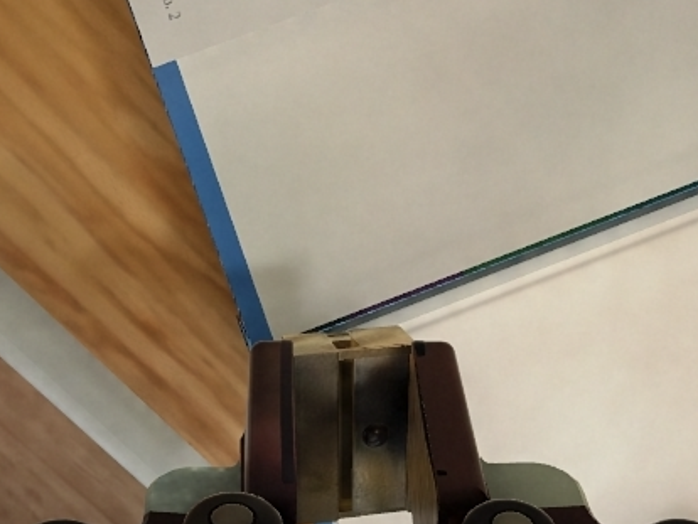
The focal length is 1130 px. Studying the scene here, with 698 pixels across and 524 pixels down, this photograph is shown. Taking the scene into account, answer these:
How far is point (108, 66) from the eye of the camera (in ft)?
0.821

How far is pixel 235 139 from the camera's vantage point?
0.216m

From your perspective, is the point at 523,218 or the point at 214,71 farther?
the point at 523,218

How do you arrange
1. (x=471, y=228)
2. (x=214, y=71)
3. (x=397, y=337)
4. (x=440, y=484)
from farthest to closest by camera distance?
(x=471, y=228)
(x=214, y=71)
(x=397, y=337)
(x=440, y=484)

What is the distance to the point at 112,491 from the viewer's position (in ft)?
3.395

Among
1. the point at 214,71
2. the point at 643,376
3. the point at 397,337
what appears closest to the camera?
the point at 397,337

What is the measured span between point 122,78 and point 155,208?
30 mm

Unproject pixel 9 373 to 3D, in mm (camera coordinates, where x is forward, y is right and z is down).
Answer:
(991, -304, 99)

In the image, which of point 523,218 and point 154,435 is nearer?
point 523,218

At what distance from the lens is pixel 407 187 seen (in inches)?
9.05

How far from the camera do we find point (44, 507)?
3.358ft

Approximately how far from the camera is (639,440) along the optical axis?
0.869 feet

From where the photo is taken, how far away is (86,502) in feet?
3.385

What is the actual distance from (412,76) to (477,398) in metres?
0.076

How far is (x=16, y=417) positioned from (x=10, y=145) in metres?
0.802

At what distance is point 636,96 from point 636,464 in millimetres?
87

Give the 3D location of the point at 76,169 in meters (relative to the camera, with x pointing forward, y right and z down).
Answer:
(0.253, -0.062, -0.021)

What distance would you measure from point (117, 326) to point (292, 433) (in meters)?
0.122

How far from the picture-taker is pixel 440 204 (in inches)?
9.20

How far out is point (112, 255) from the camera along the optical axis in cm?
25.9

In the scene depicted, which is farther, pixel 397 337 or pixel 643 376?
pixel 643 376

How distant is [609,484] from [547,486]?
0.413 ft

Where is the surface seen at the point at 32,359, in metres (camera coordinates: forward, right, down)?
(0.266, -0.076, 0.023)
